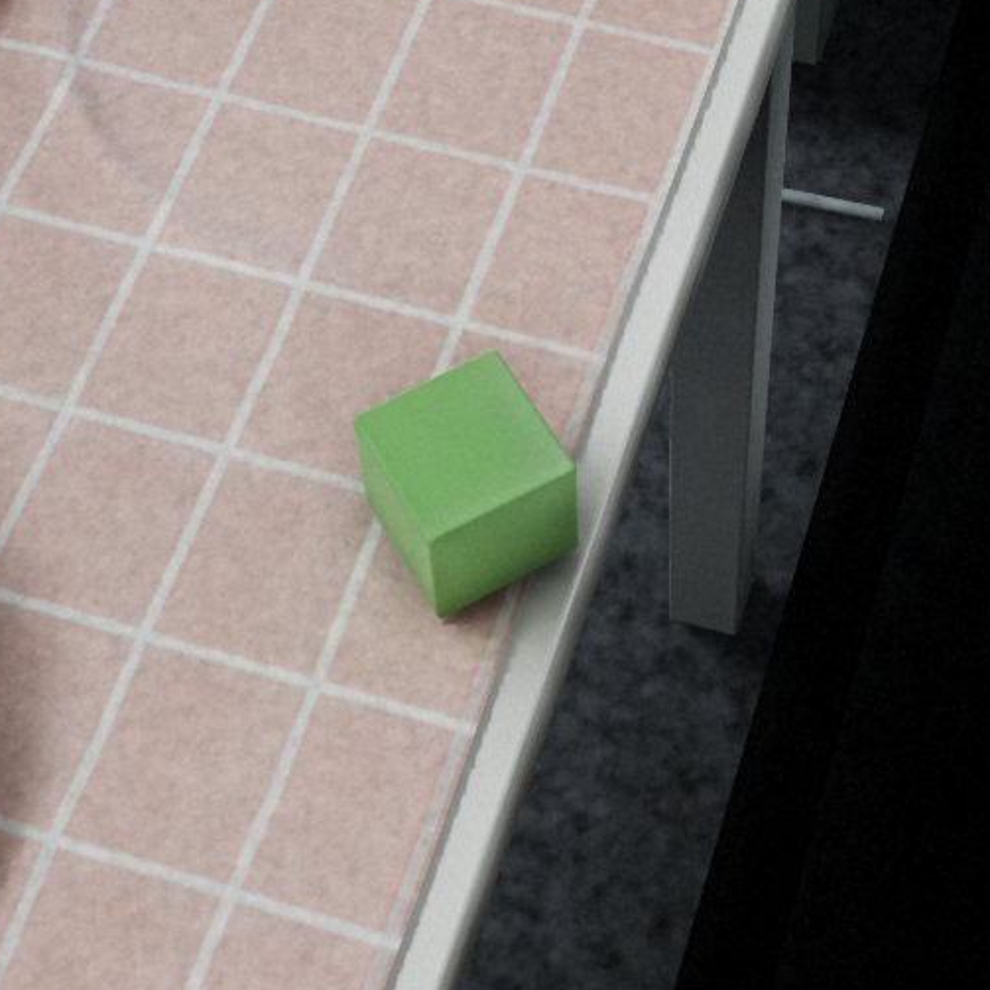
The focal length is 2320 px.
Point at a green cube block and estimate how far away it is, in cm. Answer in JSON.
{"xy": [481, 522], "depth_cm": 46.3}
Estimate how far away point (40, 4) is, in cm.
58.4
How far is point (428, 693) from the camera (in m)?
0.479
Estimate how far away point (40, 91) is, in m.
0.568
